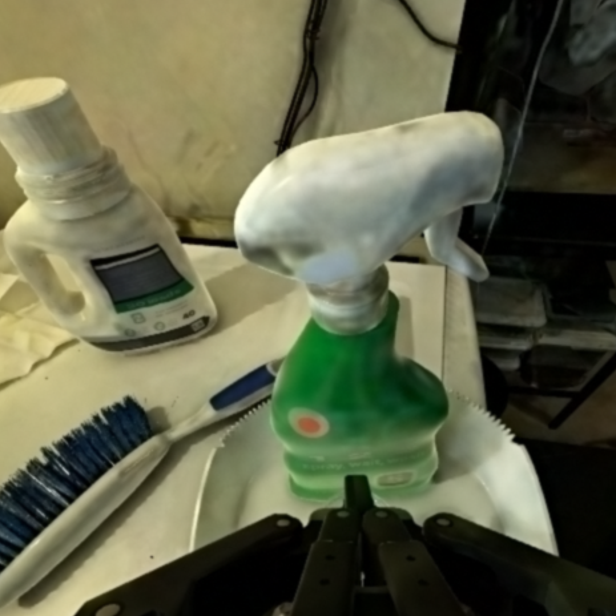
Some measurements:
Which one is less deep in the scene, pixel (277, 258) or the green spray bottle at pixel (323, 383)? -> pixel (277, 258)
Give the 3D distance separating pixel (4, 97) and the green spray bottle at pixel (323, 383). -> 283 mm
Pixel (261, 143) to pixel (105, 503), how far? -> 471 mm
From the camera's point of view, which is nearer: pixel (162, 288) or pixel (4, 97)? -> pixel (4, 97)
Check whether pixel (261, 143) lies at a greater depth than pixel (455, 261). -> yes
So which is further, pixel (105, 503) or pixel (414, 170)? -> pixel (105, 503)
